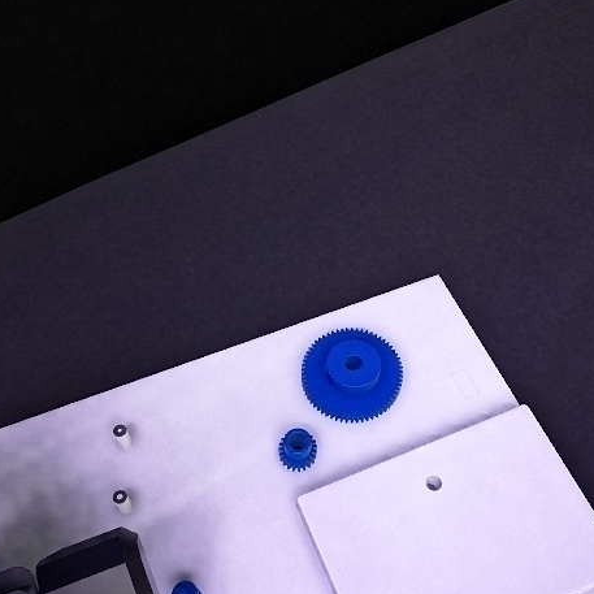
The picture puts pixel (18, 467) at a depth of 16.5 inches.
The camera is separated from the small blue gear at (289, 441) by 16.2 inches.
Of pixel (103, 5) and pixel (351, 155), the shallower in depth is pixel (351, 155).
